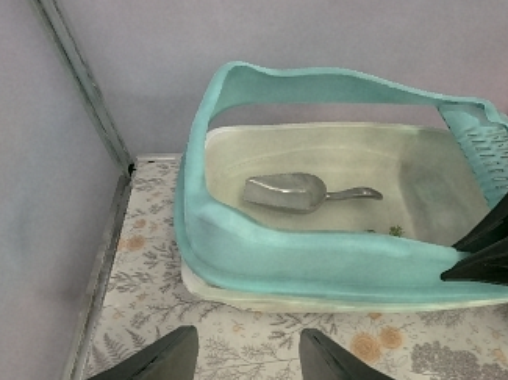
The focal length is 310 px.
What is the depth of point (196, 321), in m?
0.449
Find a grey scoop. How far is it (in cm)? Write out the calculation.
Location: (279, 196)
Edges: (244, 193), (382, 193)
Size in the image = 382 − 244 = 138 px
Physical size ≈ 23.2 cm
Distance = focal length × physical size / size in the image = 310 × 23.2 / 138 = 52.1 cm
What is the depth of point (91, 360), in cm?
42.1
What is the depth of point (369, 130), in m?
0.546
